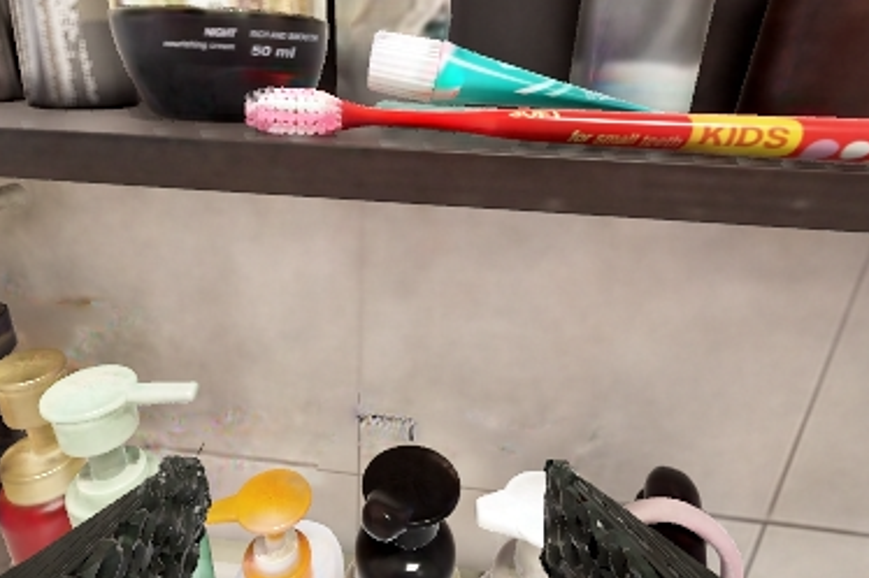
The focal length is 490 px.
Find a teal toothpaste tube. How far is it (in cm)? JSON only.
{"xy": [475, 70], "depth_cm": 15.0}
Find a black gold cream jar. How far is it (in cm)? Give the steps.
Pixel: (203, 52)
Edge pixels: (126, 64), (322, 64)
Size in the image = 322 - 126 = 196 px
Physical size ≈ 6.4 cm
Depth = focal length · physical size / size in the image = 490 · 6.4 / 196 = 16.0 cm
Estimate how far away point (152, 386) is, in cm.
18.7
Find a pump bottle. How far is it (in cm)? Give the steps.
Pixel: (396, 560)
Edge pixels: (353, 552), (455, 552)
Size in the image = 455 - 353 = 102 px
Physical size ≈ 4.4 cm
Depth = focal length · physical size / size in the image = 490 · 4.4 / 102 = 21.1 cm
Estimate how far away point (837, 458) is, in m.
0.28
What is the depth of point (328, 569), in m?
0.24
